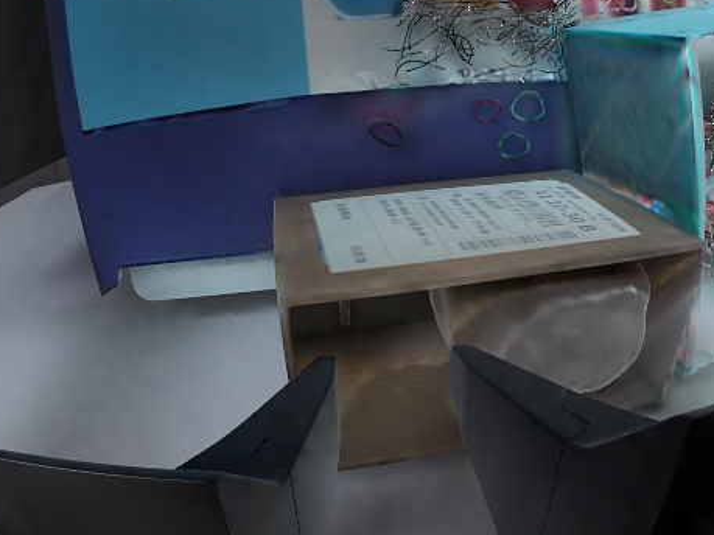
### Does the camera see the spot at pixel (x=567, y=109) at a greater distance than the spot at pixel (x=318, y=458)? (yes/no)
yes

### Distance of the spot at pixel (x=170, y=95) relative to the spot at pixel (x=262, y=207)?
I'd say 76 millimetres.

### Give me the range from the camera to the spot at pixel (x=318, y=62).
Its depth is about 228 millimetres.

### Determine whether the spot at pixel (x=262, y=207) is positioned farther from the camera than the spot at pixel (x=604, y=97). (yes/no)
yes

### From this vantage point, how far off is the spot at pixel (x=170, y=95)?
It's 224 millimetres away.

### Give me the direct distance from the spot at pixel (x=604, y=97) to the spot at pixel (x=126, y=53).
Close to 242 millimetres.

